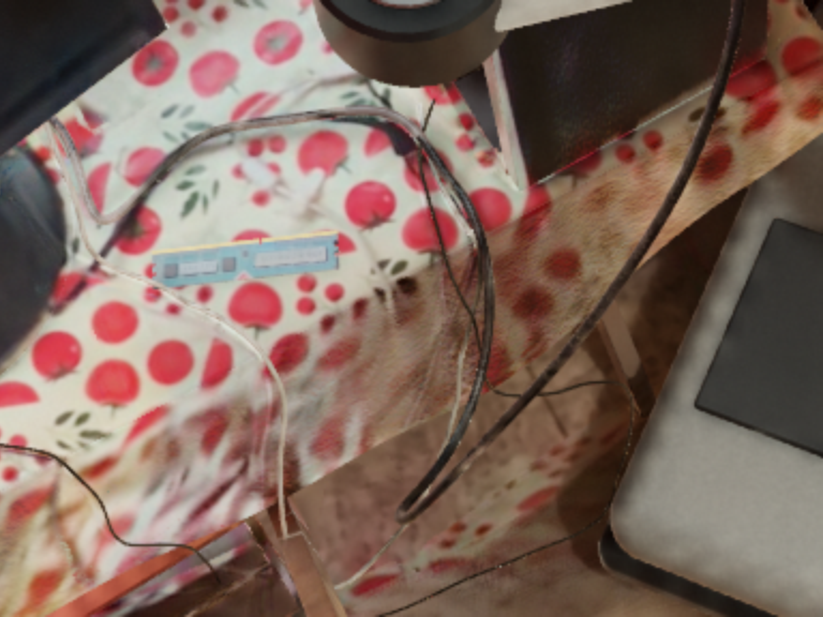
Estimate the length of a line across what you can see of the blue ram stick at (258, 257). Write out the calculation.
Physical size ≈ 13.3 cm
Edge pixels: (152, 270), (338, 249)
Size in the image = √((338 − 152)² + (270 − 249)²) = 187 px
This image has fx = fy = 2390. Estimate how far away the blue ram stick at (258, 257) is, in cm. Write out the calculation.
Depth = focal length × physical size / size in the image = 2390 × 13.3 / 187 = 170.0 cm
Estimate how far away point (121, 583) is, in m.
1.961
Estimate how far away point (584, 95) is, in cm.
156.1
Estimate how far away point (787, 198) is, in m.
2.216
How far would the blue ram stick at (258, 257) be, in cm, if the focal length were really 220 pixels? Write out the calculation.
Depth = focal length × physical size / size in the image = 220 × 13.3 / 187 = 15.6 cm
